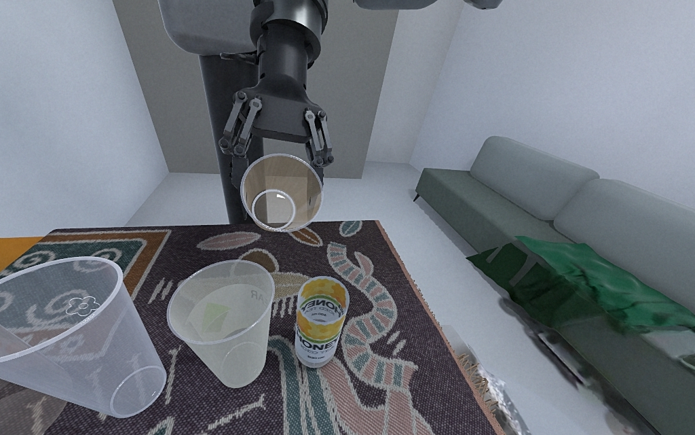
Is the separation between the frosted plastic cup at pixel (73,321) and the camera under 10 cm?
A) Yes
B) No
B)
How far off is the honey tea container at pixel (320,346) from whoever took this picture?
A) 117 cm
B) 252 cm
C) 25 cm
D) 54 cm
C)
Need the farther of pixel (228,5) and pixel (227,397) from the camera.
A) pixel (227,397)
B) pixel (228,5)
B)
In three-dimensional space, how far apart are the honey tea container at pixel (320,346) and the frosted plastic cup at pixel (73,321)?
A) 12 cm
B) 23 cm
B)
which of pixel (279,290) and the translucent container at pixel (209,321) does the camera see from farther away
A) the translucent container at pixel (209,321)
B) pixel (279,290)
B)
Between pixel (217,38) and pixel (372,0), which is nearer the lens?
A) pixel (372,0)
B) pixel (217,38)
A)
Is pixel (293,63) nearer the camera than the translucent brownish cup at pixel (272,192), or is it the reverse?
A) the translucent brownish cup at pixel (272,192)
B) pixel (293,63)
B)
